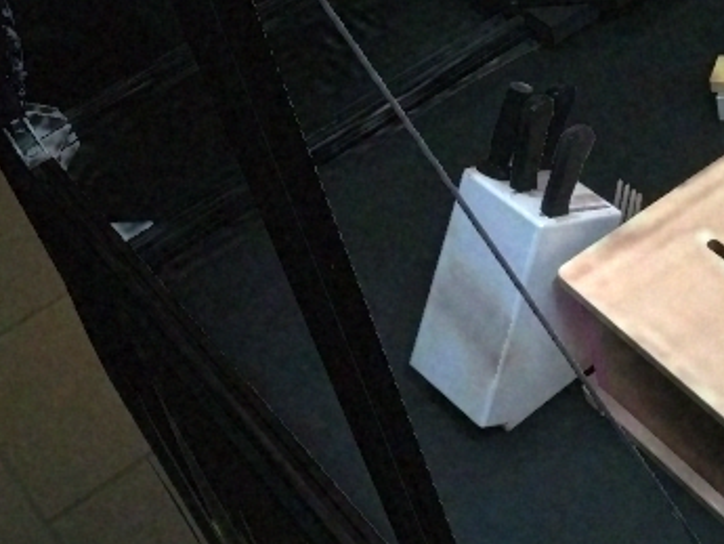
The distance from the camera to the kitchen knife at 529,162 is 88.7 cm.
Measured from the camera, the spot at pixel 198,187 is 117.1 cm away.
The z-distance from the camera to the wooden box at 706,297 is 83.2 cm.
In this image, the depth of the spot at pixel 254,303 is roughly 107.3 cm.
